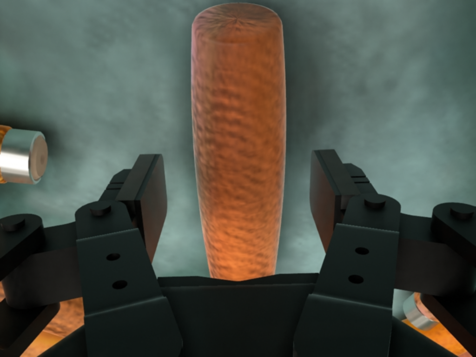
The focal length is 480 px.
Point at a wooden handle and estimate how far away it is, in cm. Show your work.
Position in the image: (241, 183)
Edges: (193, 142), (285, 141)
Apparent size = sqrt((285 - 193)^2 + (142 - 141)^2) = 92 px
True size ≈ 2.8 cm
Distance from the camera = focal length * true size / apparent size = 480 * 2.8 / 92 = 14.6 cm
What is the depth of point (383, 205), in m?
0.11
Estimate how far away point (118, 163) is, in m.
0.18
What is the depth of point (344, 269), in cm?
8.1
